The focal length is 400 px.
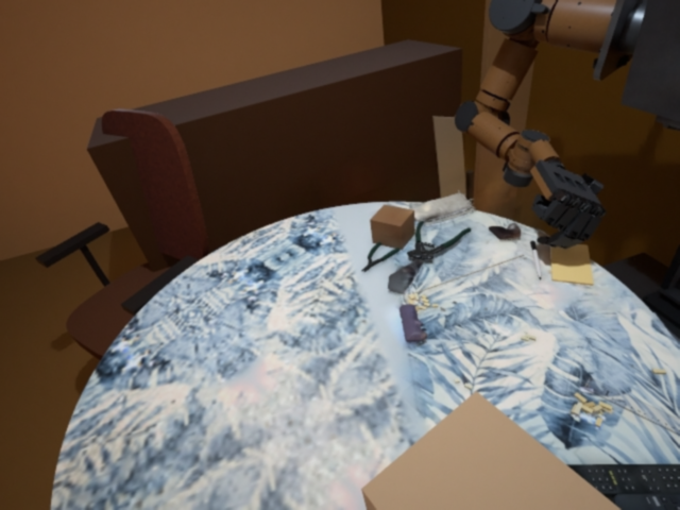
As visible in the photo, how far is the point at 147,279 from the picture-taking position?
1669mm

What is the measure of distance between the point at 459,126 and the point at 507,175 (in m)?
0.260

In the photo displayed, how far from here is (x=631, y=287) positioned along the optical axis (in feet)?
4.474

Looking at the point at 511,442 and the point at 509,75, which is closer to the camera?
the point at 511,442

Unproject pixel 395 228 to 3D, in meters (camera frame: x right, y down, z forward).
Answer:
(0.146, -0.068, 1.057)

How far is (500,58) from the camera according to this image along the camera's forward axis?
1.199 meters

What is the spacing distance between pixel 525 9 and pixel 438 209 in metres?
0.549

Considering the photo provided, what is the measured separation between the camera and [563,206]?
85.2 cm

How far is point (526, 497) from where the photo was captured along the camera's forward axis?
478 mm

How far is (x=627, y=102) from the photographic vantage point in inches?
37.03

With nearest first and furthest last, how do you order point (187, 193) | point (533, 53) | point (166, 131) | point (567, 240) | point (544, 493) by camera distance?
point (544, 493)
point (567, 240)
point (533, 53)
point (166, 131)
point (187, 193)

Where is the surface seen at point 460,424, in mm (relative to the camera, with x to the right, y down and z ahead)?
(167, 234, 559)

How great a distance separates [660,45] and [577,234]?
1.367 ft

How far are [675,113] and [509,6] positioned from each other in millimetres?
485

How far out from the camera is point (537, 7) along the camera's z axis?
1012 millimetres

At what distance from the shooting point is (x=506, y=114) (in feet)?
4.322

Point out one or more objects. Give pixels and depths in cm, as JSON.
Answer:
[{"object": "dark grey elongated slab", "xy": [408, 272], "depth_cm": 99.1}, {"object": "green pliers", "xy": [419, 243], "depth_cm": 107.0}, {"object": "yellow board", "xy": [562, 264], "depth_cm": 95.3}, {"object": "clear plastic ruler", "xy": [639, 407], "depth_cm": 66.4}, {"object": "off-white cloth", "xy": [431, 216], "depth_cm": 115.7}, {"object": "brown cardboard box", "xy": [389, 231], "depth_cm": 107.4}]

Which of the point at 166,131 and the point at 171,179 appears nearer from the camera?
the point at 166,131
